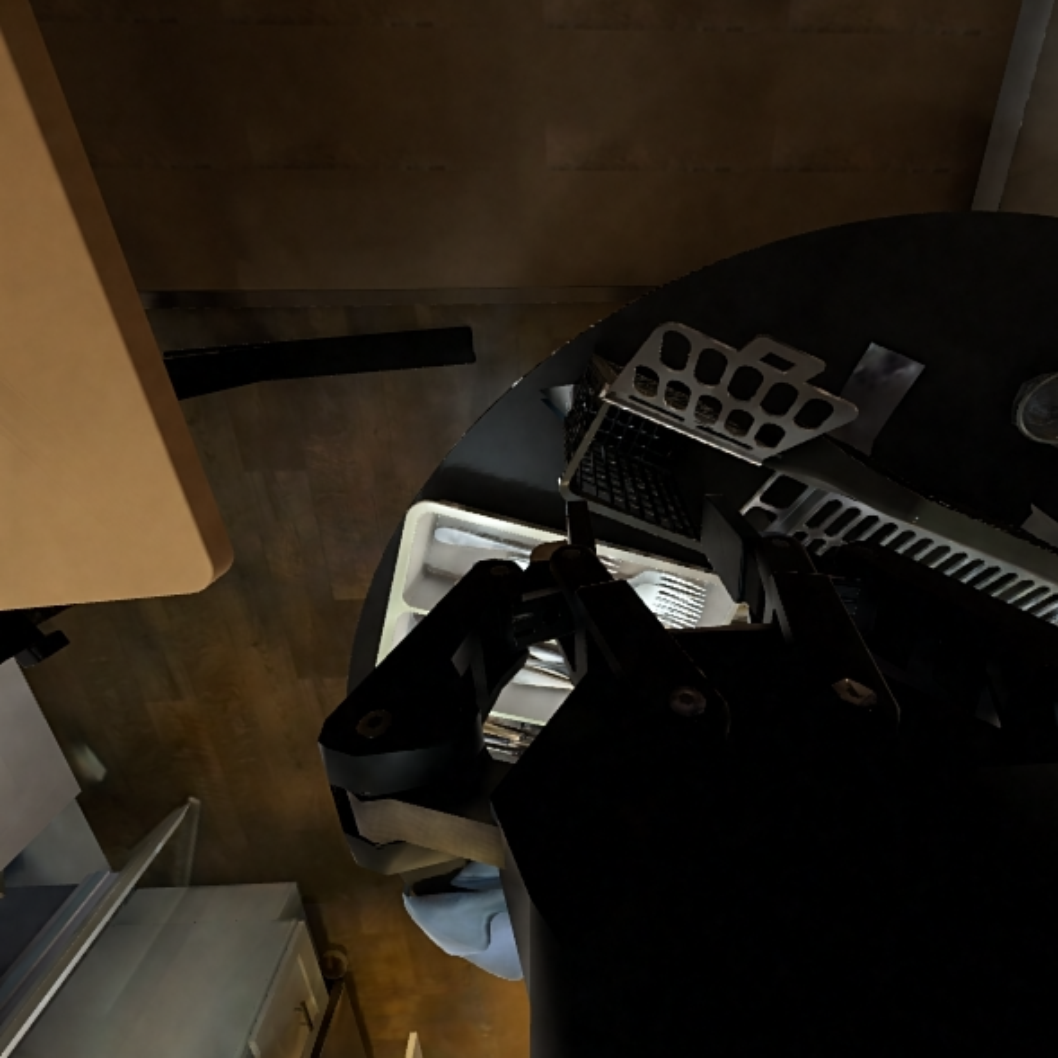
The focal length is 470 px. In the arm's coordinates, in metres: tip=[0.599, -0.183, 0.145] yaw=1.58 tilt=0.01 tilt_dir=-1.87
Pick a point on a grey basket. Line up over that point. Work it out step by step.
Grey basket: pixel (730, 458)
Spot straight below the gripper: (596, 406)
Offset right in the image ≈ 0.077 m
Offset up in the image ≈ -0.018 m
Image right, in the arm's axes = (cos(yaw), sin(yaw)) = (cos(1.58), sin(1.58)) = (-0.009, 1.000)
Image up, in the arm's axes = (-sin(yaw), cos(yaw)) = (-1.000, -0.009)
Move = offset right × image right + offset up × image up = 0.077 × (-0.009, 1.000) + (-0.018) × (-1.000, -0.009) = (0.017, 0.077) m
Target = tip + move = (0.599, -0.183) + (0.017, 0.077) = (0.616, -0.106) m
Length of the move = √(0.017² + 0.077²) = 0.079 m
Lined up already (within 0.02 m)? 0.079 ≥ 0.02, so no
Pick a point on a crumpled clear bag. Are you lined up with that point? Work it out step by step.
Crumpled clear bag: pixel (1057, 412)
Spot straight below the gripper: (596, 406)
Offset right in the image ≈ 0.360 m
Offset up in the image ≈ -0.012 m
Image right, in the arm's axes = (cos(yaw), sin(yaw)) = (cos(1.58), sin(1.58)) = (-0.009, 1.000)
Image up, in the arm's axes = (-sin(yaw), cos(yaw)) = (-1.000, -0.009)
Move = offset right × image right + offset up × image up = 0.360 × (-0.009, 1.000) + (-0.012) × (-1.000, -0.009) = (0.009, 0.360) m
Target = tip + move = (0.599, -0.183) + (0.009, 0.360) = (0.608, 0.177) m
Length of the move = √(0.009² + 0.360²) = 0.360 m
Lined up (within 0.02 m)? 0.360 ≥ 0.02, so no
